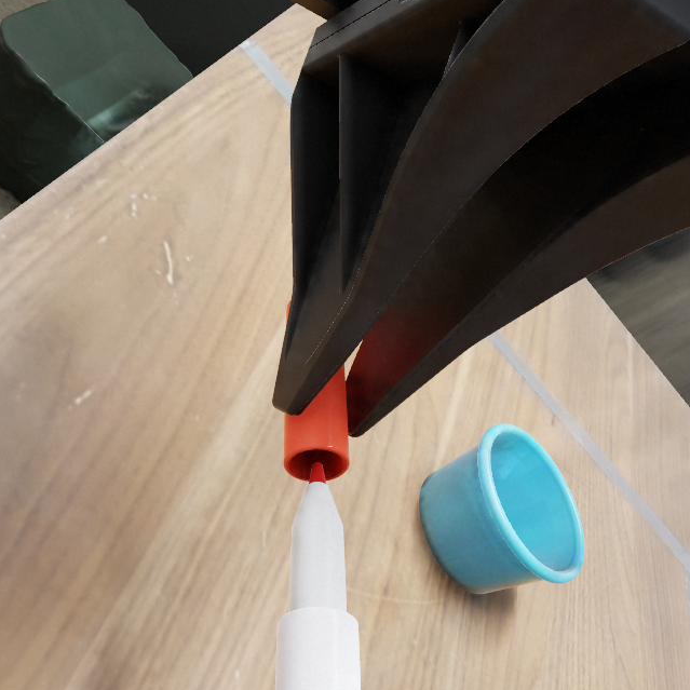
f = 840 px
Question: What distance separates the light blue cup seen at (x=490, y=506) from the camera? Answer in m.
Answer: Roughly 0.354 meters.

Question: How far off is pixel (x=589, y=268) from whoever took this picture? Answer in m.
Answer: About 0.165 meters.

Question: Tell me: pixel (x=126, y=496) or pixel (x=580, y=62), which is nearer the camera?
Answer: Pixel (x=580, y=62) is closer to the camera.

